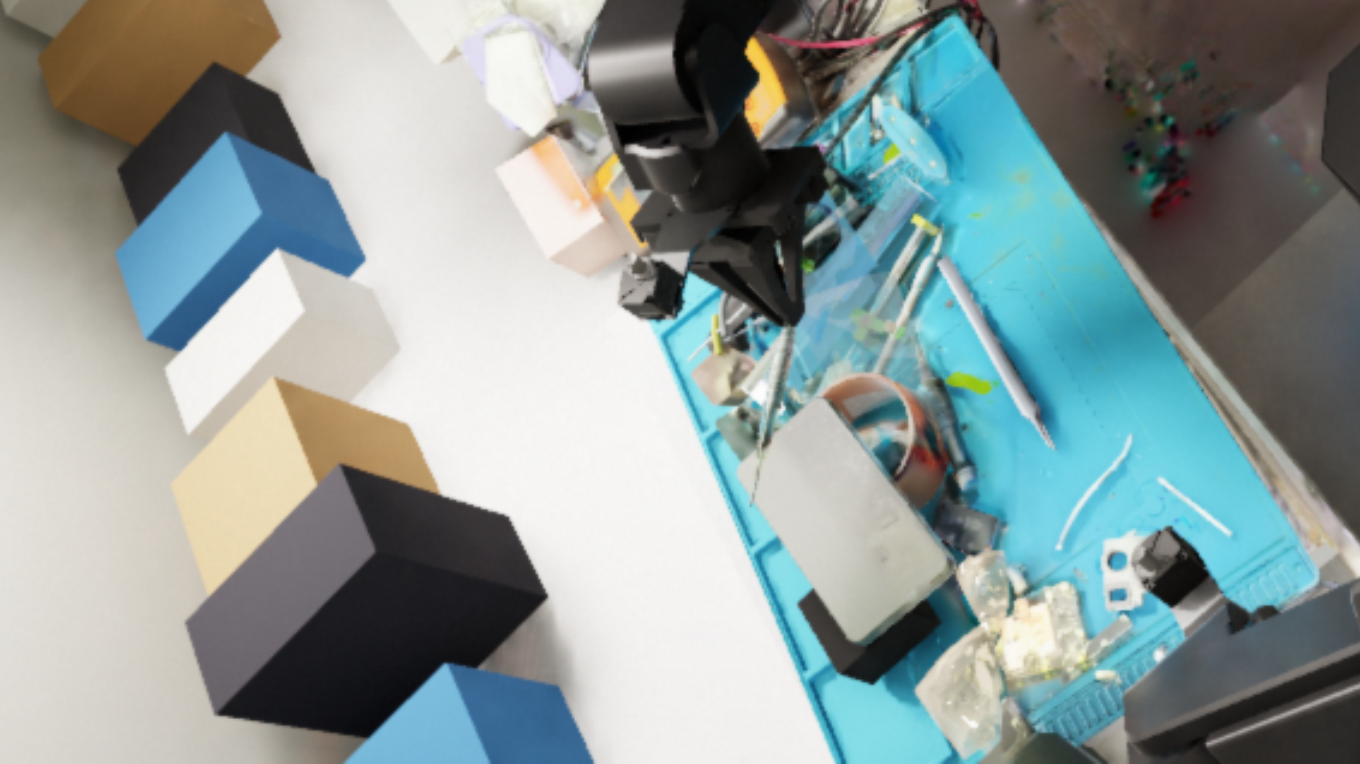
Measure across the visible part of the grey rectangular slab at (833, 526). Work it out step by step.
True size ≈ 7.9 cm
Edge pixels: (793, 558), (894, 480)
Size in pixels = sqrt((894 - 793)^2 + (558 - 480)^2) = 128 px
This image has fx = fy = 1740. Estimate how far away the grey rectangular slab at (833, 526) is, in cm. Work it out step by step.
Distance = focal length * true size / size in pixels = 1740 * 7.9 / 128 = 107.4 cm
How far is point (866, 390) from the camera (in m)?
1.09
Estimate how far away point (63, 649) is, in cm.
111.8
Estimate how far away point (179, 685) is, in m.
1.18
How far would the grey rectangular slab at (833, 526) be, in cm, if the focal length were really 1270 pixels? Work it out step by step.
Distance = focal length * true size / size in pixels = 1270 * 7.9 / 128 = 78.4 cm
